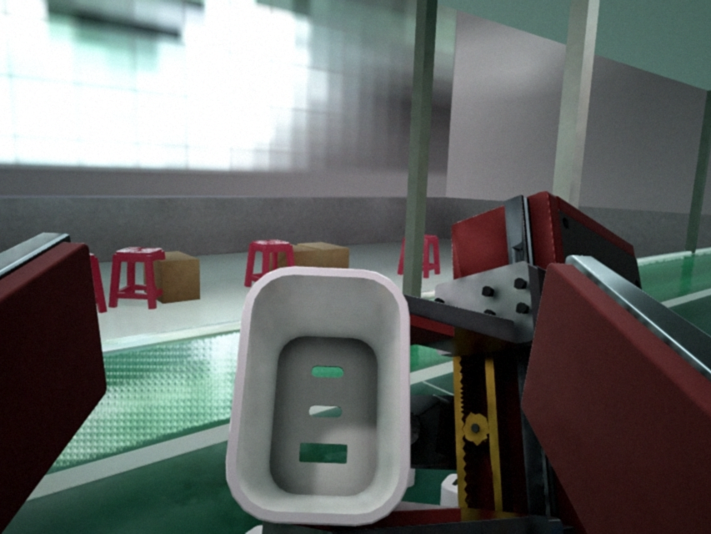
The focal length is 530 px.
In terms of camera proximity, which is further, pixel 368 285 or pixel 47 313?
pixel 368 285

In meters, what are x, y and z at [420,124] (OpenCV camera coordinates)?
(0.172, -0.376, 1.400)

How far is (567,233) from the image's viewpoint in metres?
0.187

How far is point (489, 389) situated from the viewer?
0.175 metres

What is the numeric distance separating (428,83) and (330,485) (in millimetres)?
1389

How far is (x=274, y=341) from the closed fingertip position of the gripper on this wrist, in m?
0.056

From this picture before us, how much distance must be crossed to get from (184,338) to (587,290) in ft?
3.602

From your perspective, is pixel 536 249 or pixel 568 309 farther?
pixel 536 249

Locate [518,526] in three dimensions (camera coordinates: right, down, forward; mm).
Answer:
(44, 70, 142)

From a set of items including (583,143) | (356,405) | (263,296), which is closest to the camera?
(263,296)

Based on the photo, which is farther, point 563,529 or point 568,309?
point 563,529

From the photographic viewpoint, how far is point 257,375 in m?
0.105

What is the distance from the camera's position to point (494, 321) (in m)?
0.158

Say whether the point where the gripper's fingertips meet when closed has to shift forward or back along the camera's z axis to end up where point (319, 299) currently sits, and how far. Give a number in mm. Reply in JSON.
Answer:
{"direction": "forward", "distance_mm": 36}

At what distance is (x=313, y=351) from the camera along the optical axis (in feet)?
0.465

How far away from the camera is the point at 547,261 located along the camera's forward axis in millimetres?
178

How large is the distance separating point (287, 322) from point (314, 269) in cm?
3.2

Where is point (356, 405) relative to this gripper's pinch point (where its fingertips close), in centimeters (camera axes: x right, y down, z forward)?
(0.6, 2.7, 6.2)

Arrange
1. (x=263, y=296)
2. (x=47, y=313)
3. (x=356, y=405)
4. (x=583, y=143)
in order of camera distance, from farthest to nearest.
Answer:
(x=583, y=143) → (x=356, y=405) → (x=263, y=296) → (x=47, y=313)

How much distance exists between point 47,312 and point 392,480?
0.206 ft

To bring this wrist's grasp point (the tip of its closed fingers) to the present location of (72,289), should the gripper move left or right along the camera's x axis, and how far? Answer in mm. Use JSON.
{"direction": "left", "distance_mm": 30}

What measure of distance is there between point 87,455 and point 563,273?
2.298 ft

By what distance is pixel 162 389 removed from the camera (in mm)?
829

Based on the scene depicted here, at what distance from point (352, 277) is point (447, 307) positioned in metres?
0.054

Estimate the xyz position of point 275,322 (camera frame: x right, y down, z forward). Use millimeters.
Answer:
(-18, 13, 119)

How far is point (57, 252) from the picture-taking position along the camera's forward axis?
0.213 ft

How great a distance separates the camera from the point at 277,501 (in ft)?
0.333
